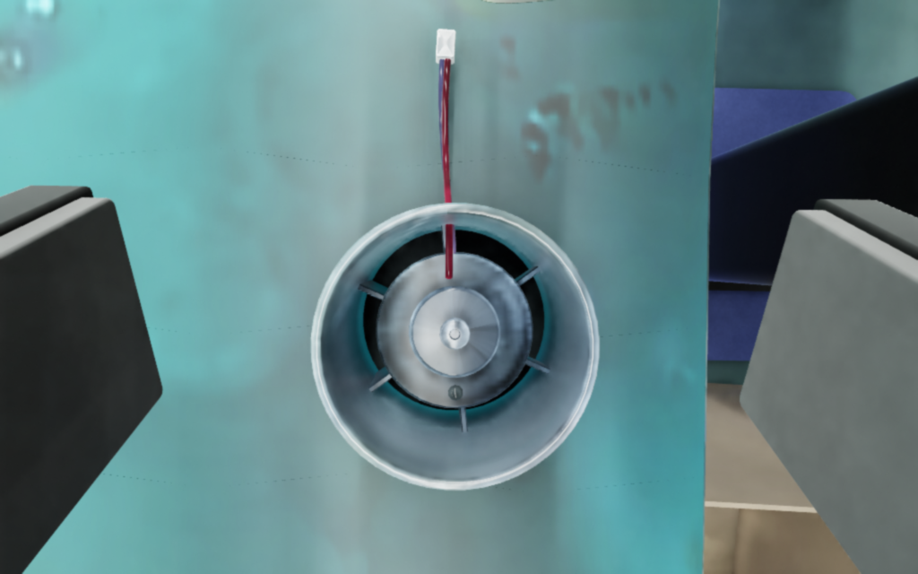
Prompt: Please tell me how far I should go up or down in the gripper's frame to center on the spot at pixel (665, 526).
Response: Go 3.8 in down.

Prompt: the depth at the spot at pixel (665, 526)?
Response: Its depth is about 6.2 in.

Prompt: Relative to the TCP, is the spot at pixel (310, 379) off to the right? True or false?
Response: false

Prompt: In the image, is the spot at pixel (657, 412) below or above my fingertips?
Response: The spot at pixel (657, 412) appears below the fingertips in the image.

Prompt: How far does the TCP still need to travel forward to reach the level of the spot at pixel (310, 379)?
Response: It's 2.6 in.

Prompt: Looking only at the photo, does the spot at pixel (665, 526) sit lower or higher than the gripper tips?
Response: The spot at pixel (665, 526) is lower in the photo.

